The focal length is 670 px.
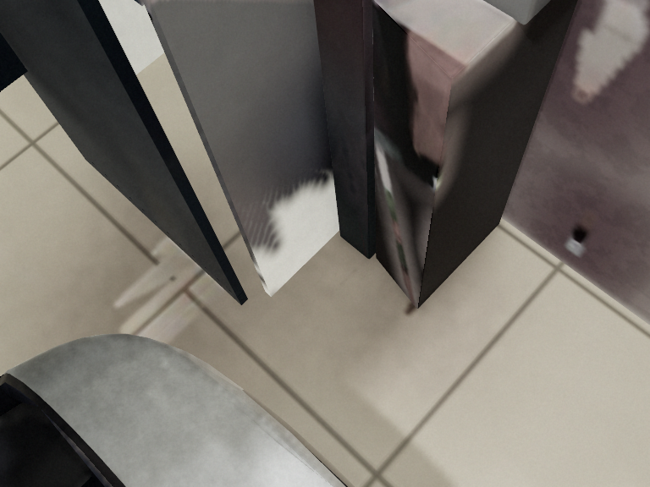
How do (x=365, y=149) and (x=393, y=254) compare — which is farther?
(x=393, y=254)

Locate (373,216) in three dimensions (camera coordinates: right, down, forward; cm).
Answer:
(7.5, -4.2, 102.5)

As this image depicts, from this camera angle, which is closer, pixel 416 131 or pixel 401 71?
pixel 401 71

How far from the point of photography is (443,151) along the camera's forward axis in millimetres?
680

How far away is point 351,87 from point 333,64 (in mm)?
33

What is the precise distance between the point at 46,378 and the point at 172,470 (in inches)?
7.58

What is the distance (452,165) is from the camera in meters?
0.734

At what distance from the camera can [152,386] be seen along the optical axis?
72.7 centimetres

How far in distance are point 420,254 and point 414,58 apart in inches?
14.56

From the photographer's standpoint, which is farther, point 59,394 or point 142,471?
point 59,394

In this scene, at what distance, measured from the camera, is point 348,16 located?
652 mm

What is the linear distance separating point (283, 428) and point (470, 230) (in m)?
0.448

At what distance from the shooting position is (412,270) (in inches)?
39.55

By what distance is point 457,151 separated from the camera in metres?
0.717

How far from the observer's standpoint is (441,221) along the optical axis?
2.802 ft

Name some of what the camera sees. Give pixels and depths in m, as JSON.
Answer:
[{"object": "tall dark box", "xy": [432, 119], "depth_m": 0.651}]

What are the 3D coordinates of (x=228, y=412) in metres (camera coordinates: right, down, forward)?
(-0.103, 0.181, 0.718)

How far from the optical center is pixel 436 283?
1.088 meters
